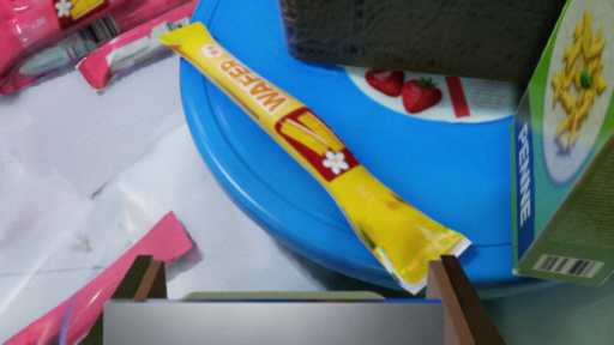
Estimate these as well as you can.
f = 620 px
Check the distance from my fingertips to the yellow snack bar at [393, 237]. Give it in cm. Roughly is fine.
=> 15 cm
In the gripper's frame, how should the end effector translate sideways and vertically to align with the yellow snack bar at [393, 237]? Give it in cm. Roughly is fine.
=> right by 4 cm and down by 5 cm
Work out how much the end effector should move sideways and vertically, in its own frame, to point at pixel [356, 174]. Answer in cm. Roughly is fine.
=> right by 3 cm and down by 3 cm
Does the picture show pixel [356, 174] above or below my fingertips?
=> above
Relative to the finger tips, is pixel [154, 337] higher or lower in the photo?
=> lower
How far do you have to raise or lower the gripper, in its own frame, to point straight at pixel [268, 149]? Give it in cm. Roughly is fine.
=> down by 3 cm
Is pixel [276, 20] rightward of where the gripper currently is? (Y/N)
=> N
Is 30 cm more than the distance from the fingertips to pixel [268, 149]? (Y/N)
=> Y
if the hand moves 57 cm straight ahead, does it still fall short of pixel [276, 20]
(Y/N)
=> N
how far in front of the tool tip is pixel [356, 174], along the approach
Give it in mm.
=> 161 mm
